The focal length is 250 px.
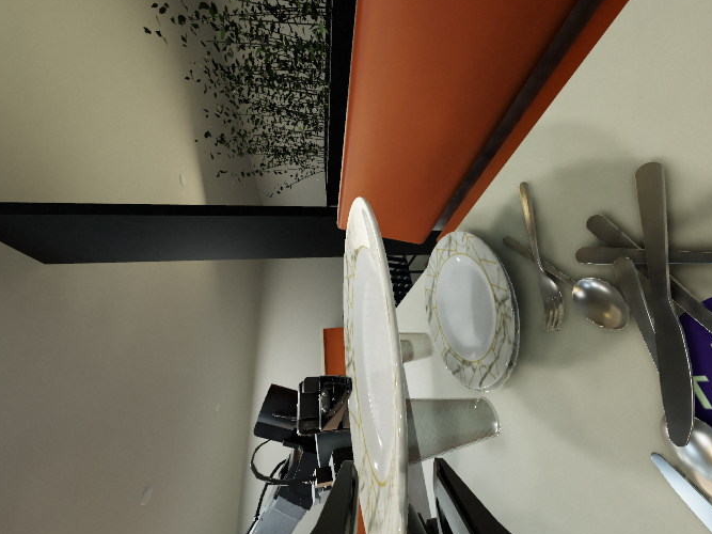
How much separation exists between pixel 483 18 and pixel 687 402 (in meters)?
0.659

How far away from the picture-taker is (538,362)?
296 millimetres

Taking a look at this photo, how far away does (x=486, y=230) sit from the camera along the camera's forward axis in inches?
15.00

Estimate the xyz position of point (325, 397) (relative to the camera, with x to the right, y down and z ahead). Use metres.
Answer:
(-0.040, 0.176, 0.345)

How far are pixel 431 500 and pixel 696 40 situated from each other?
85.3cm

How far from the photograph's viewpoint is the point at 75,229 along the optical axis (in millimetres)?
1106

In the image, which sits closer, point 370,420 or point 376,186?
point 370,420

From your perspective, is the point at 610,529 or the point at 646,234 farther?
the point at 610,529

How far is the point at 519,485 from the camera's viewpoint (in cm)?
33.3

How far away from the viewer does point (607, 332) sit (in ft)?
0.725

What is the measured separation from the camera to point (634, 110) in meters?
0.196

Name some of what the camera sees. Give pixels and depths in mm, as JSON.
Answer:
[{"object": "silver fork", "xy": [546, 285], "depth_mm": 278}, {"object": "silver knife", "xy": [663, 311], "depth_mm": 175}, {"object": "white marbled plate", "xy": [370, 457], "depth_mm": 207}]

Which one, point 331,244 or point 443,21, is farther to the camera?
point 331,244

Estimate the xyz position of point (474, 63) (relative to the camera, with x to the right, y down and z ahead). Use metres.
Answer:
(0.263, -0.448, 0.543)

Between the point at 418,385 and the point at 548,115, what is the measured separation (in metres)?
0.626

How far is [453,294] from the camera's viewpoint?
0.460 meters

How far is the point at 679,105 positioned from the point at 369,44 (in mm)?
560

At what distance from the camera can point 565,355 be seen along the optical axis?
10.32 inches
